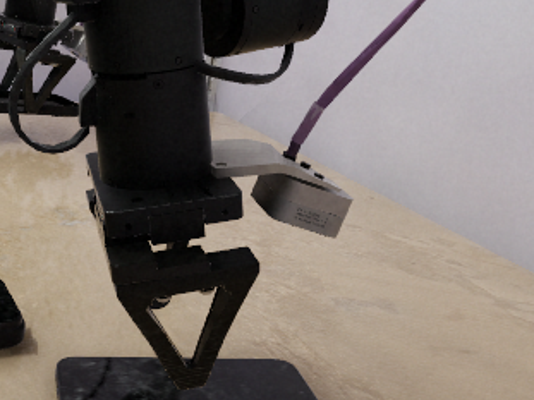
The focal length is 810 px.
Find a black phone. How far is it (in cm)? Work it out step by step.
Location: (136, 388)
Edge pixels: (56, 394), (313, 394)
Size in pixels = 313 - 56 = 257 px
Actual size ≈ 14.7 cm
Distance from the camera = focal length × actual size / size in pixels = 810 × 14.7 / 257 = 46.3 cm
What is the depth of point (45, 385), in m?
0.46
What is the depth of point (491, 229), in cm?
87.3
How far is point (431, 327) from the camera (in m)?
0.64
